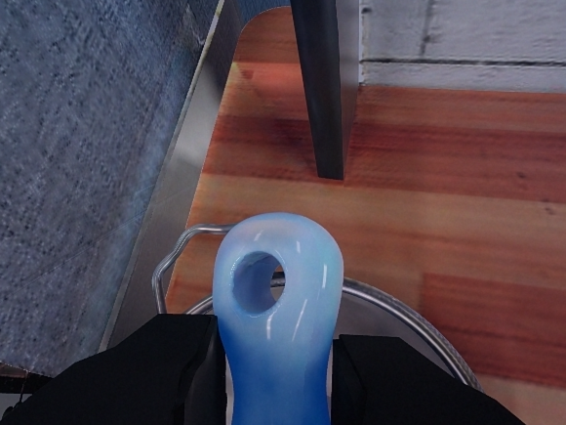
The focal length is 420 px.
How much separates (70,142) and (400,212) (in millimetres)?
121

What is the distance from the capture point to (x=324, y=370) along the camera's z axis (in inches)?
2.65

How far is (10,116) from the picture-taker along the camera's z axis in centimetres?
12.7

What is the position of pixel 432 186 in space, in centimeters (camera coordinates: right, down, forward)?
(5.4, -1.0, 15.3)

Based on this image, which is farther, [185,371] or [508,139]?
[508,139]

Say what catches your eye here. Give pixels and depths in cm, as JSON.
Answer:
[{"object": "scoop", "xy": [292, 332], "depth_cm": 6.2}]

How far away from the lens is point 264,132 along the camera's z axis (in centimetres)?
17.5

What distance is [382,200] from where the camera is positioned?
0.506 ft

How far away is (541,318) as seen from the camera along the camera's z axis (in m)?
0.130

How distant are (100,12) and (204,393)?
159 millimetres

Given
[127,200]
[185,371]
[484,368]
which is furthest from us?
[127,200]

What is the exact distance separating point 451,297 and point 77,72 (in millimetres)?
151

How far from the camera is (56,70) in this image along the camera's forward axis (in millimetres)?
143

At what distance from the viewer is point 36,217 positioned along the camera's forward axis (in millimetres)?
138

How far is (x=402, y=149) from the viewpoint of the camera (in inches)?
6.35

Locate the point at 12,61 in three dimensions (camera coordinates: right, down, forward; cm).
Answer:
(-8.2, -4.6, 12.7)

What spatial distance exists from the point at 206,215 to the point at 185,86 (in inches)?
3.79

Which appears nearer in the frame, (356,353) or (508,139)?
(356,353)
